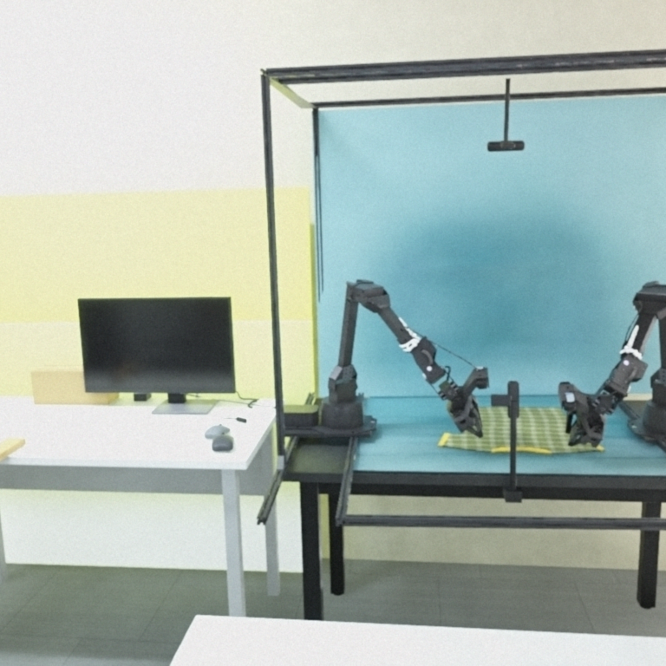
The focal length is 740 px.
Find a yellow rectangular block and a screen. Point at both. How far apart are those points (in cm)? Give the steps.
Yellow rectangular block: pixel (8, 447), depth ≈ 213.3 cm
Screen: pixel (185, 357), depth ≈ 251.7 cm
Offset in the image plane ≈ 50.5 cm
Depth offset = 251.7 - 213.3 = 38.4 cm
Distance = sqrt(offset in the image plane^2 + depth offset^2) = sqrt(50.5^2 + 38.4^2) = 63.4 cm
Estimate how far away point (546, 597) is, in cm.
265.8
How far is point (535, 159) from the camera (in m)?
2.410
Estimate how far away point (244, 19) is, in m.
2.652
